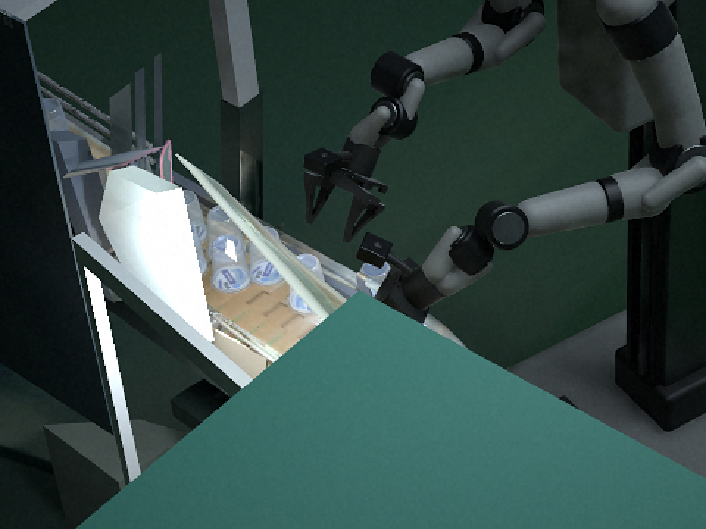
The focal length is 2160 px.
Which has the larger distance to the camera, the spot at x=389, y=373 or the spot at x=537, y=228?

The spot at x=537, y=228

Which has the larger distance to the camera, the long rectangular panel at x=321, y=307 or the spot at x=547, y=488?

The long rectangular panel at x=321, y=307

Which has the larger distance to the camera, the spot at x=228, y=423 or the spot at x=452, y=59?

The spot at x=452, y=59

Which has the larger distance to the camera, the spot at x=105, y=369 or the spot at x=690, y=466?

The spot at x=690, y=466

